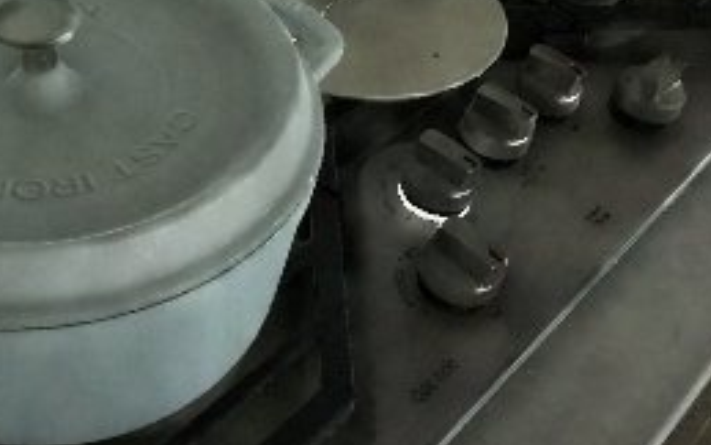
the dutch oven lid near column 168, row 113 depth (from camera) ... 16 inches
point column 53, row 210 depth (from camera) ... 14 inches
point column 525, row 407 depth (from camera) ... 21 inches
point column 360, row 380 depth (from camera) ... 20 inches
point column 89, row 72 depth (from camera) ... 16 inches
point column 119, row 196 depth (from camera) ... 14 inches
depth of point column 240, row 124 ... 16 inches
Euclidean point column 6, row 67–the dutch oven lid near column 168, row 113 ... 3 inches
